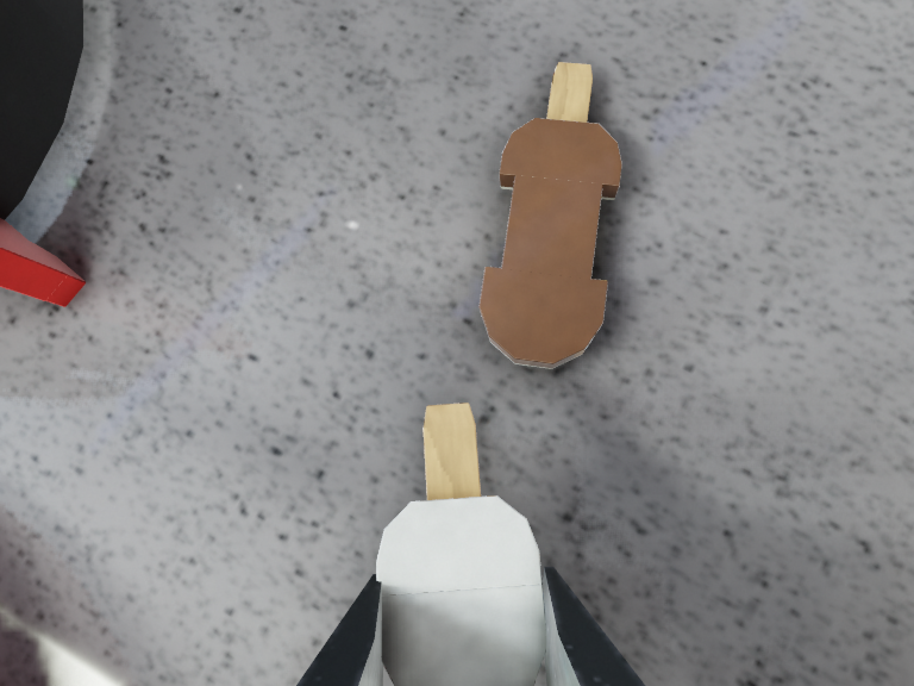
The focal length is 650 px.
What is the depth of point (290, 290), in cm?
15.1
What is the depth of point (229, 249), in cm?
15.4
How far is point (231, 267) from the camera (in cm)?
15.3
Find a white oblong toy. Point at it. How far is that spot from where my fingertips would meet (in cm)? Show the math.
Where the fingertips would meet: at (464, 602), depth ≈ 10.5 cm
White oblong toy: at (451, 617), depth ≈ 10.0 cm
Forward = object depth - fingertip depth = 10.0 - 10.5 = -0.5 cm
Right of the fingertips ≈ -0.2 cm
Down from the fingertips ≈ 0.0 cm
Distance = sqrt(forward^2 + right^2 + down^2) = sqrt((-0.5)^2 + (-0.2)^2 + 0.0^2) = 0.5 cm
